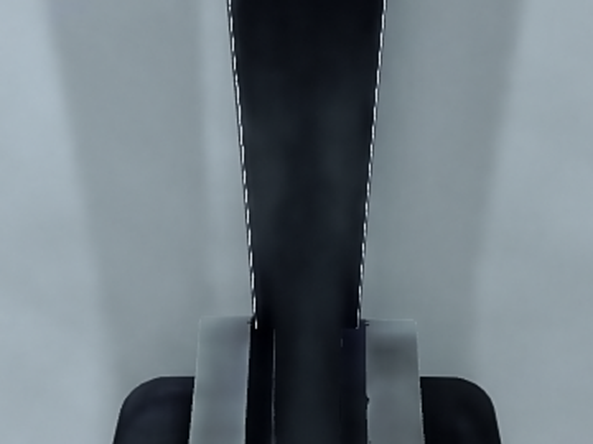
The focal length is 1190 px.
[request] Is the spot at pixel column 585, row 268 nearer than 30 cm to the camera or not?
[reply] yes
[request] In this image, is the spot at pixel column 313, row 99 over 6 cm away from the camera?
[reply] yes
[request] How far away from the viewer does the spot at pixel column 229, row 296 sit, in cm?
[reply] 13.0 cm
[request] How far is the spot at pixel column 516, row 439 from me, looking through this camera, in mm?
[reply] 148 mm
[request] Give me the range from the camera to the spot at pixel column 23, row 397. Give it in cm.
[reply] 14.3 cm
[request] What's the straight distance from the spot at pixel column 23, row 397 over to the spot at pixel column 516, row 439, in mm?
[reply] 60 mm
